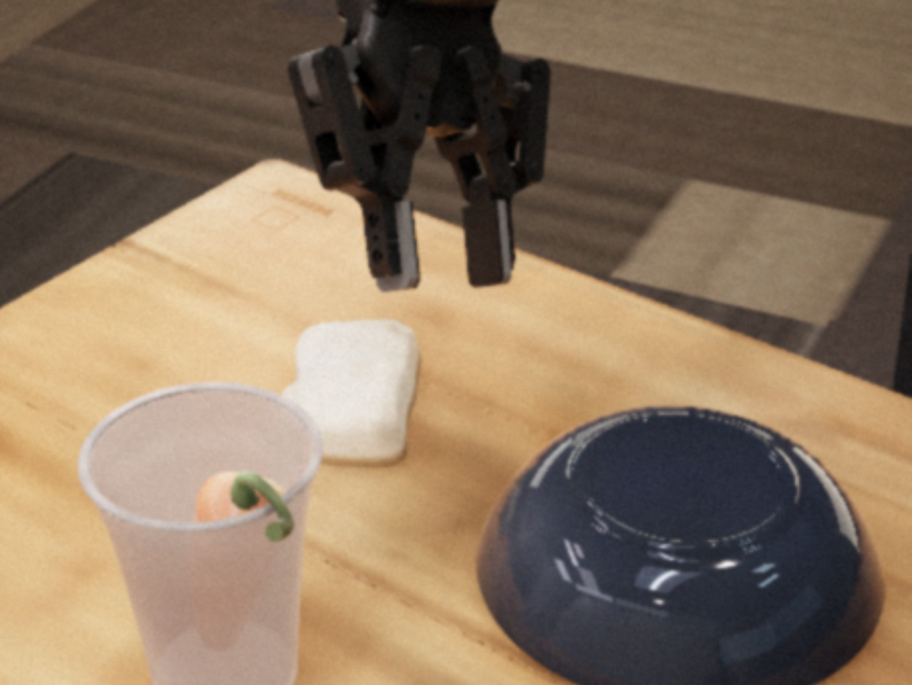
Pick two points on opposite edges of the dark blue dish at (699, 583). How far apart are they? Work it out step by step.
Actual size ≈ 19.2 cm
Edges: (475, 557), (879, 557)
Apparent size = 879 − 475 = 404 px
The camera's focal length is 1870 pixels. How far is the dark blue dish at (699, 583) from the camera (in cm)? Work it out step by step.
Depth = focal length × actual size ÷ apparent size = 1870 × 19.2 ÷ 404 = 88.9 cm
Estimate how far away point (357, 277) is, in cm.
116.8
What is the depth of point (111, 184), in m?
2.35
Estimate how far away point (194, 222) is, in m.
1.23
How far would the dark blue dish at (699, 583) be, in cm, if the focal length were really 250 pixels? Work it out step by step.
Depth = focal length × actual size ÷ apparent size = 250 × 19.2 ÷ 404 = 11.9 cm
